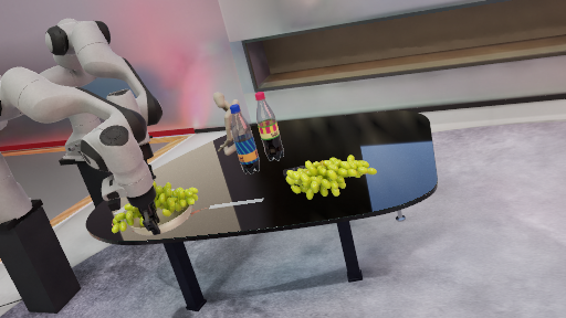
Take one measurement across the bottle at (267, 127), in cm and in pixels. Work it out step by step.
Real size ≈ 21.4 cm
Endpoints: (260, 98), (276, 159)
Size in pixels = √((276 − 260)² + (159 − 98)²) = 63 px
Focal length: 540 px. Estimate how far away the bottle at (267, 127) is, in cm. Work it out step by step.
Distance = focal length × real size ÷ size in pixels = 540 × 21.4 ÷ 63 = 183.4 cm
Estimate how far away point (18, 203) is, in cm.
186.3
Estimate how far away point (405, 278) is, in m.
1.713
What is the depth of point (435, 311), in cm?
155.3
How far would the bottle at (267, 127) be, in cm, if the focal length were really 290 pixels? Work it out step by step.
Distance = focal length × real size ÷ size in pixels = 290 × 21.4 ÷ 63 = 98.5 cm
